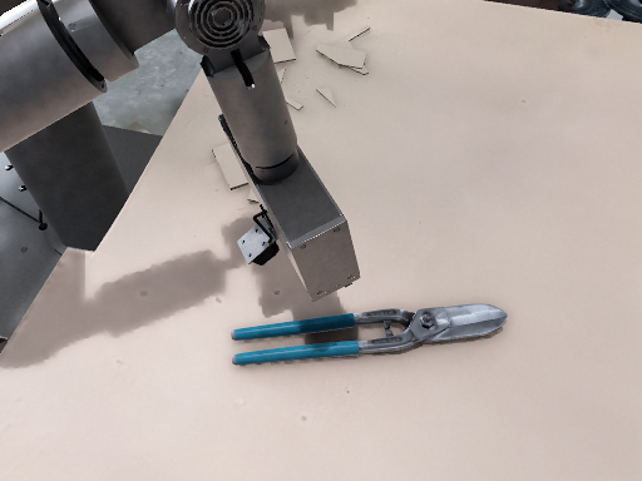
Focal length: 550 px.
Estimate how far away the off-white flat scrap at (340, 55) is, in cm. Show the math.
True size ≈ 6.7 cm
Endpoints: (319, 52), (364, 60)
Size in the image = √((364 − 319)² + (60 − 52)²) = 46 px
Distance from the camera = focal length × true size ÷ size in the image = 550 × 6.7 ÷ 46 = 80.1 cm
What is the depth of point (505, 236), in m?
0.635
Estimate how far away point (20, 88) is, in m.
0.299
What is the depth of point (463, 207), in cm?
65.8
